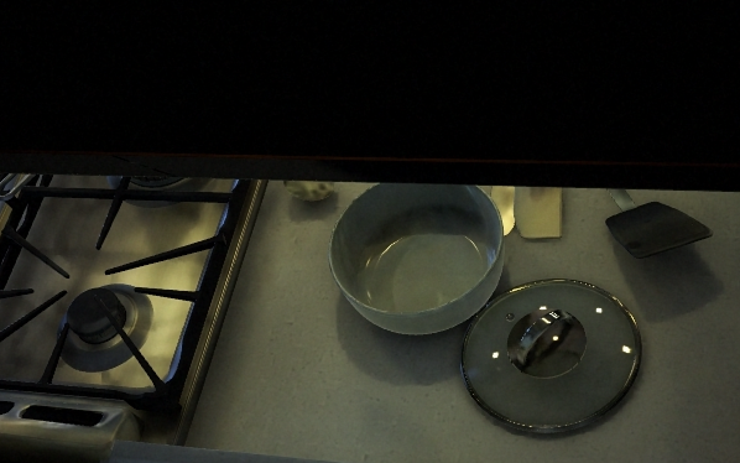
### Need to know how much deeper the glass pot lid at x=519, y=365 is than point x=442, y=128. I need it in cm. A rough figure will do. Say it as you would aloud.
Fifty-three centimetres

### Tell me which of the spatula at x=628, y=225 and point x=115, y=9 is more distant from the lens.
The spatula at x=628, y=225

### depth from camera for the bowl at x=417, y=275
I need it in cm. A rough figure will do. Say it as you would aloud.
One hundred twenty-seven centimetres

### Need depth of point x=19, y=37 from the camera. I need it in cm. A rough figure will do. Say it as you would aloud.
Sixty-three centimetres

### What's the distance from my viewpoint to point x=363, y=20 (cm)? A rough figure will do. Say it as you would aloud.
Fifty-six centimetres

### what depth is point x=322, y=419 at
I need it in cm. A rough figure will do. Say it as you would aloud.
One hundred twenty centimetres

